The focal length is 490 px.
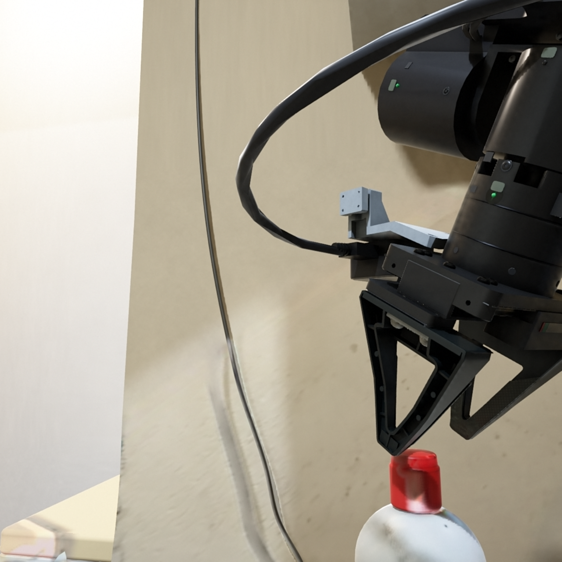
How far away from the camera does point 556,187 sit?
0.706 feet

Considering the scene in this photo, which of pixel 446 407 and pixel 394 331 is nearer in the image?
pixel 446 407

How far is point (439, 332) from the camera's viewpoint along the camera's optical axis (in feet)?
0.717

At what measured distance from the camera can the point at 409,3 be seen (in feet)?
2.151

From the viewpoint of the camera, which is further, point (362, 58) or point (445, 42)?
point (445, 42)

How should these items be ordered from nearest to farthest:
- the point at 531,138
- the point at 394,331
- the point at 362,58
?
the point at 362,58, the point at 531,138, the point at 394,331

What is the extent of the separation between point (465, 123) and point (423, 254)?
7.7cm

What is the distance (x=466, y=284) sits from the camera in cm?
21.1

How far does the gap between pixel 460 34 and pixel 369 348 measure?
175 mm

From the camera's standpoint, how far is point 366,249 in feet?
0.981

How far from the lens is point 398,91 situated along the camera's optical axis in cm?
28.0

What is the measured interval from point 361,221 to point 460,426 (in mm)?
139

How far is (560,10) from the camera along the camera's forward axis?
0.208 m

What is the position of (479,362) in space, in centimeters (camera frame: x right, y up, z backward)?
(8.6, -3.5, -21.3)

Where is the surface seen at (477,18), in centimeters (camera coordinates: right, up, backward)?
(5.0, 6.7, -12.6)

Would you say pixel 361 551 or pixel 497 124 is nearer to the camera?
pixel 497 124

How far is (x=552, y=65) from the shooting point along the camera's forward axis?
0.212 metres

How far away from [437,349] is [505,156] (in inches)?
3.96

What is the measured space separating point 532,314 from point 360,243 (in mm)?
105

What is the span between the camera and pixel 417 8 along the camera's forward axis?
665 mm

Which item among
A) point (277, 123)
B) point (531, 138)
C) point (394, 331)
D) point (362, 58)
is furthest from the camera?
point (394, 331)

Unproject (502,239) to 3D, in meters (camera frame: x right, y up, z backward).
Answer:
(0.102, 0.019, -0.226)

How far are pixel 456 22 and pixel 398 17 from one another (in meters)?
0.645
